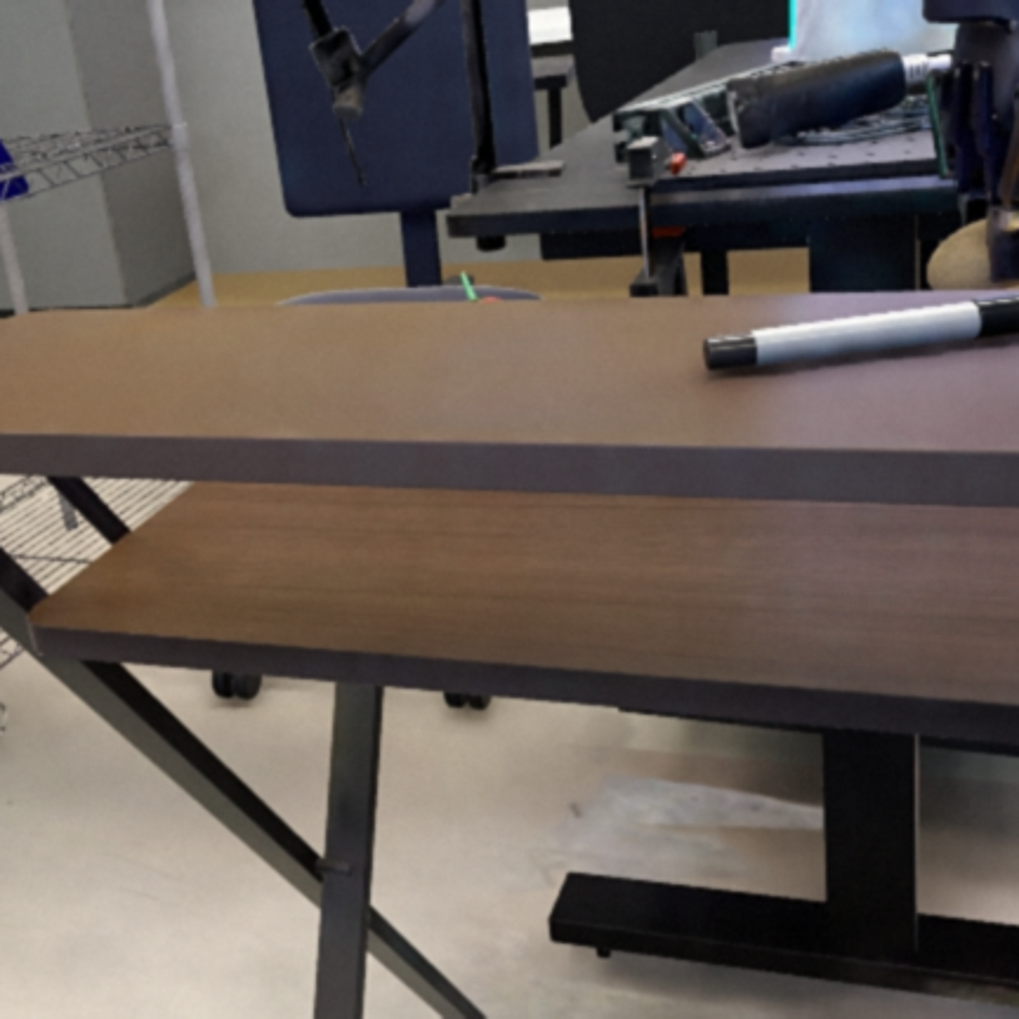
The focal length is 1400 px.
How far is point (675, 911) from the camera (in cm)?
134.3
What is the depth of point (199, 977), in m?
1.460
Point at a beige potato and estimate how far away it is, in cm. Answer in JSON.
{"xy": [954, 270], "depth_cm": 71.0}
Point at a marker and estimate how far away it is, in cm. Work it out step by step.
Location: (850, 331)
Opposite edges: (703, 355), (980, 318)
Apparent size = sqrt((980 - 703)^2 + (355 - 318)^2) = 279 px
True size: about 8.3 cm
Depth = focal length * true size / apparent size = 1400 * 8.3 / 279 = 41.6 cm
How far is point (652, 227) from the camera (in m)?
0.996
